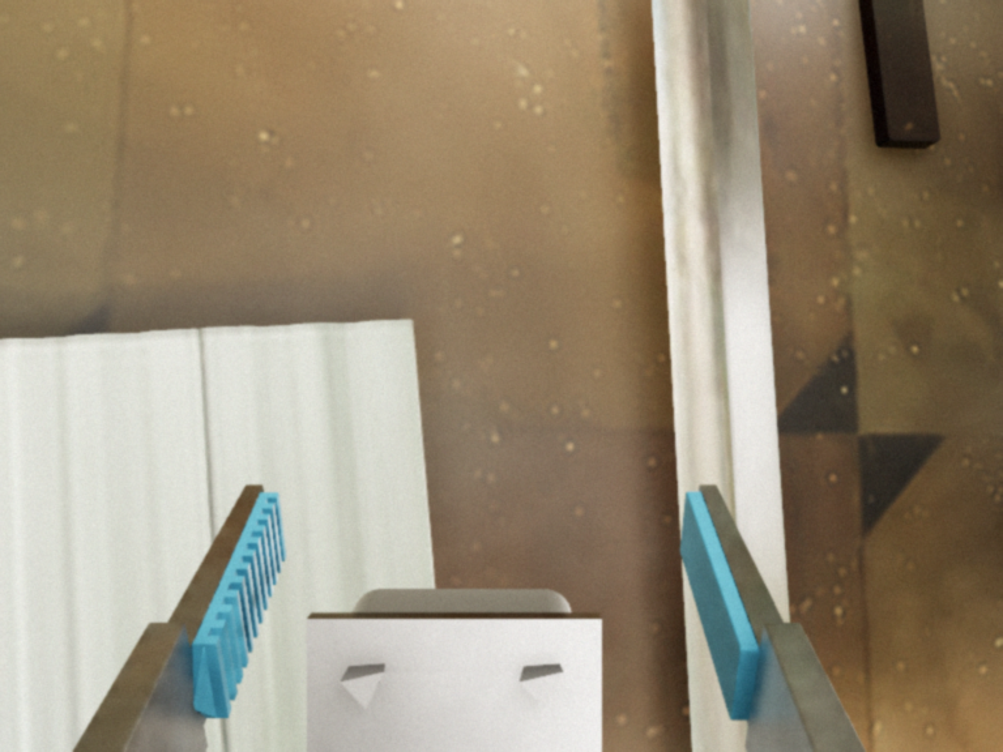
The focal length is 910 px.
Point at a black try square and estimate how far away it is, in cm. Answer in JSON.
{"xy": [910, 84], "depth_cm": 41.5}
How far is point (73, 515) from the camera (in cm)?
28.2
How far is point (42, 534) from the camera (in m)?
0.280
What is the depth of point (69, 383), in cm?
28.7
